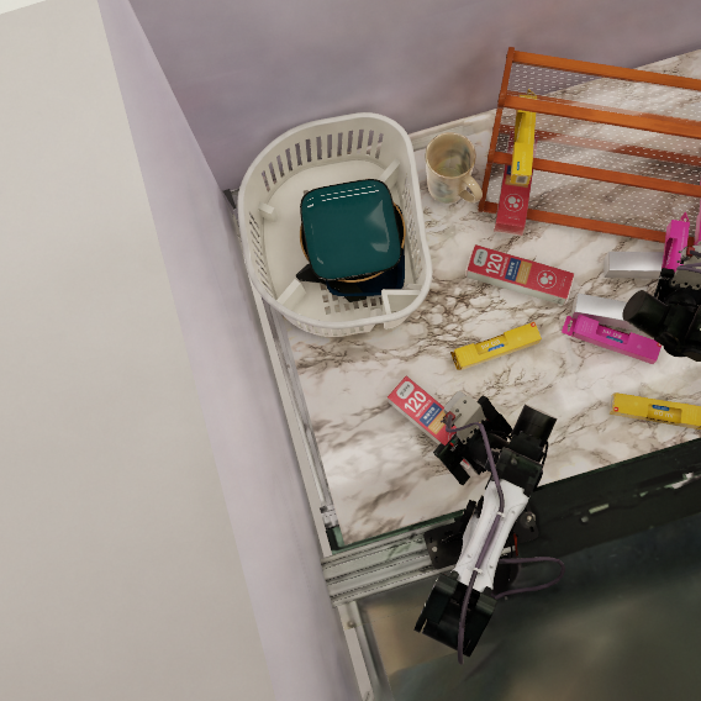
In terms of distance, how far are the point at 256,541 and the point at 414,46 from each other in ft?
3.22

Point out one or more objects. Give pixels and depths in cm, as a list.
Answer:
- beige mug [459, 156]: 188.8 cm
- dark teal container [332, 236]: 185.5 cm
- red toothpaste box [514, 269]: 185.4 cm
- yellow toothpaste box [632, 402]: 178.8 cm
- white plastic basket [398, 304]: 182.6 cm

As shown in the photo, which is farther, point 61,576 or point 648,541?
point 61,576

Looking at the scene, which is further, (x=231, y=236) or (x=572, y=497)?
(x=231, y=236)

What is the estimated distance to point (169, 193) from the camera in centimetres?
116.2

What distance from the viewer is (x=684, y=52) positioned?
6.545 ft

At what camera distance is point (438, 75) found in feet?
5.86

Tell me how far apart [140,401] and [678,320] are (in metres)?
1.55

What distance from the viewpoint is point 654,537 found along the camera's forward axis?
176.1 cm

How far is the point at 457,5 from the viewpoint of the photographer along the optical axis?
158.3 cm

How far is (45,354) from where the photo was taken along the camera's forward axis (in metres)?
2.70

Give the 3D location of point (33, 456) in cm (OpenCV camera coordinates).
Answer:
(-84.6, 28.2, 263.5)

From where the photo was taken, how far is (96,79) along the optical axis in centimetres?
290.1

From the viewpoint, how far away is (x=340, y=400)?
1.85 meters

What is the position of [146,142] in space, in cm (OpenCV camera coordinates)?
(-22.5, -23.0, 108.7)

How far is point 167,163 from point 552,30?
85.8 cm

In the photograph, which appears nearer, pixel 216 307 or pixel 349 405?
pixel 216 307

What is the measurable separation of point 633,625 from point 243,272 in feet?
3.24
